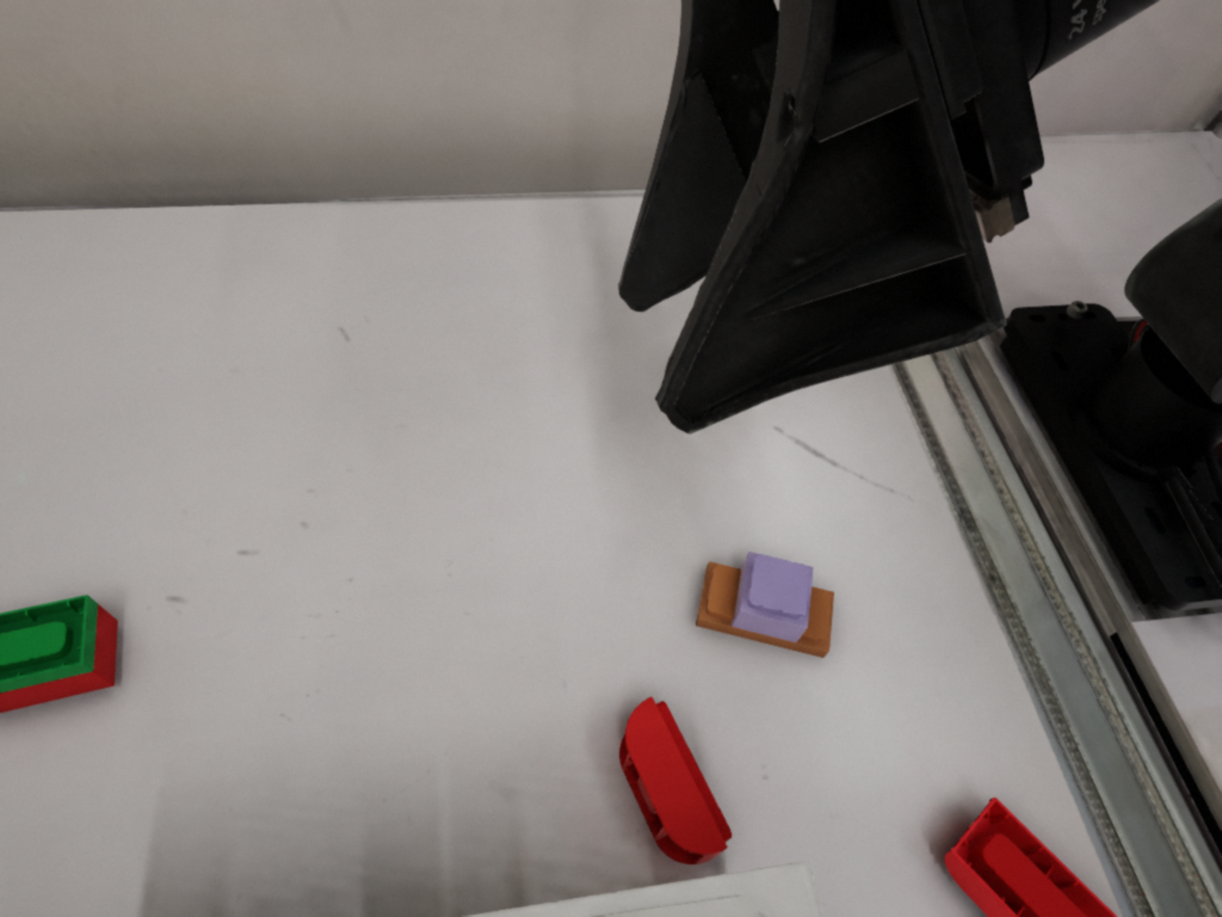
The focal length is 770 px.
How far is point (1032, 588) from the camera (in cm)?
42.4
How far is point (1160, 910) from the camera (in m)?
0.34
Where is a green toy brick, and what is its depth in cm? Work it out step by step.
Location: (71, 644)
Edges: (39, 604), (55, 680)
Size in the image = sqrt((55 - 39)^2 + (680 - 604)^2) = 78 px
Physical size: about 3.4 cm
Distance from the camera = focal length * physical size / size in the image = 770 * 3.4 / 78 = 33.6 cm
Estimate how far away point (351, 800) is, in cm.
32.5
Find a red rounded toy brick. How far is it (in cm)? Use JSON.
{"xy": [680, 829], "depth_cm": 29.8}
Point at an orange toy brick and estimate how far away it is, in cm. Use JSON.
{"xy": [717, 617], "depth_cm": 37.2}
